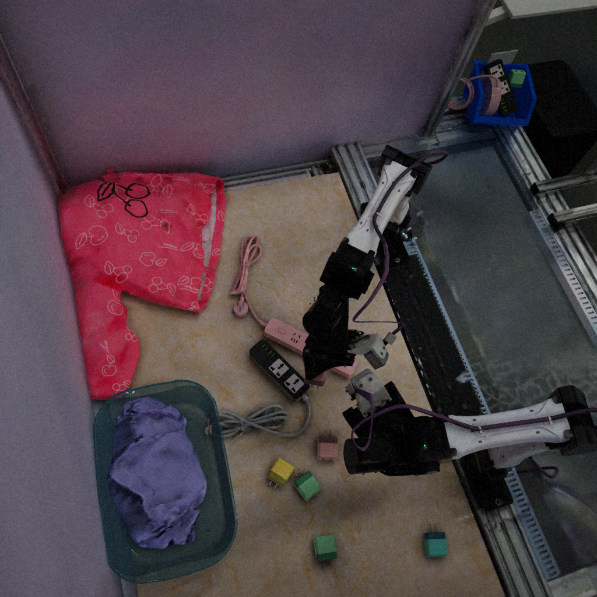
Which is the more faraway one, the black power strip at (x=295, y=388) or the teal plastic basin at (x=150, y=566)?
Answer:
The black power strip, by depth.
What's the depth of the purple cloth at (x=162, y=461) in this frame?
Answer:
Looks like 1.1 metres.
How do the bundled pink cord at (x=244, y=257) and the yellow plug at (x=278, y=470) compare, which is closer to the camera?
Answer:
Looks like the yellow plug.
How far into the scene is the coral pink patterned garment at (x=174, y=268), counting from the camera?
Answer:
The camera is 1.4 metres from the coral pink patterned garment at (x=174, y=268).
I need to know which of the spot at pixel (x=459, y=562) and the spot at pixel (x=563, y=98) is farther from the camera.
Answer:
The spot at pixel (x=563, y=98) is more distant.
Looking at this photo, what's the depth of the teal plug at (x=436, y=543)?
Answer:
I'd estimate 1.2 metres.
